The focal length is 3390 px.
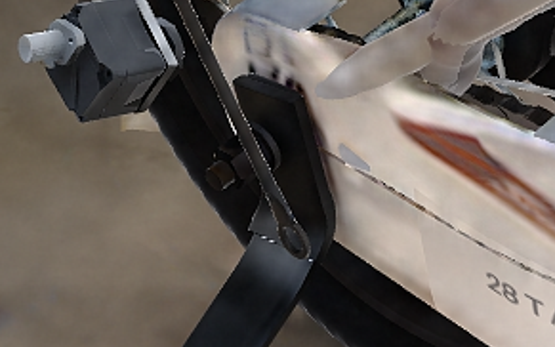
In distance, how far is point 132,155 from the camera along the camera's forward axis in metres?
1.482

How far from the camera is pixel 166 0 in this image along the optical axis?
52.24 inches

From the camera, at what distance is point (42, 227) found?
1.453 m

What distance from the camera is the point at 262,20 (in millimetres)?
1195

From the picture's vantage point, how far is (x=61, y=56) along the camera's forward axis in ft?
3.050

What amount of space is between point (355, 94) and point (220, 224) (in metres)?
0.287

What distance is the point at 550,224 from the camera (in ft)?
3.641

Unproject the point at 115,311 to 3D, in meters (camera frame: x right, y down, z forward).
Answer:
(-0.067, 0.057, 1.408)

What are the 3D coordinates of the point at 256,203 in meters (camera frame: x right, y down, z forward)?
(-0.008, 0.012, 1.353)

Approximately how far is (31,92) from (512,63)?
331 millimetres

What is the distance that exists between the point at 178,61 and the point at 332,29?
261 millimetres

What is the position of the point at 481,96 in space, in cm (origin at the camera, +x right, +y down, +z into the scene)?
(6.9, -2.6, 114.5)

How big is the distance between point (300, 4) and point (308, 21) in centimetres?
1.5

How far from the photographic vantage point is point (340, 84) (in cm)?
116.3

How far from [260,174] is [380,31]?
0.277 ft

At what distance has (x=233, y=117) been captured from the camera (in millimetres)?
1177

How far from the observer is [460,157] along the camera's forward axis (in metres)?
1.129
